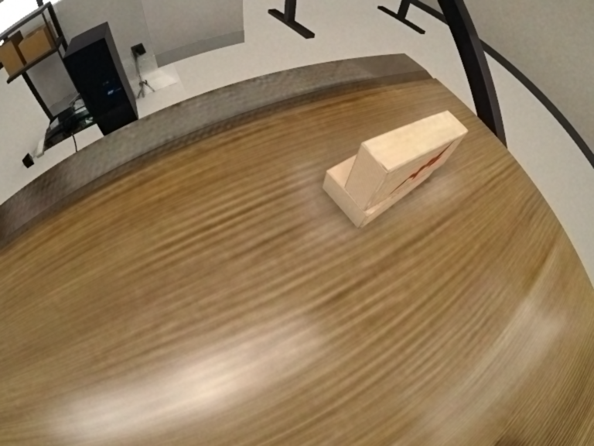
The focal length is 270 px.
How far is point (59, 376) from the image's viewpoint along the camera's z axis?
0.251 ft

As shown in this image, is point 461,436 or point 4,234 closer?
point 461,436

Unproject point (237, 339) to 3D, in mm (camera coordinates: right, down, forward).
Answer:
(-24, 46, 98)

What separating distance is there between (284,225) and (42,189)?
16.4 centimetres

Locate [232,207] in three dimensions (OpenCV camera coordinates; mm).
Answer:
(-31, -8, 124)

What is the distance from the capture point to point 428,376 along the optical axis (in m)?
0.095

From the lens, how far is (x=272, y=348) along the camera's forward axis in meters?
0.098

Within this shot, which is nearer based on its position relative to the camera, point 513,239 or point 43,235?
point 43,235

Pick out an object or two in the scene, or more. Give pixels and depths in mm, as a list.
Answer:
- flat wooden block [336,190]: 123 mm

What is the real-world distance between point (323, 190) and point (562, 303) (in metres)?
0.184

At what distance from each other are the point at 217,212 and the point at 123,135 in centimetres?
9.2

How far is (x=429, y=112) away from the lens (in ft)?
0.571

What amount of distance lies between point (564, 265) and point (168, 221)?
10.31 inches

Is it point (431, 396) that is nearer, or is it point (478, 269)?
point (431, 396)

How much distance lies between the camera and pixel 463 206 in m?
0.137

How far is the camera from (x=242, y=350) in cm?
9.6

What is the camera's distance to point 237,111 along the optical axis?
154 mm

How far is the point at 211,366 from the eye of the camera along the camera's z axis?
92 mm
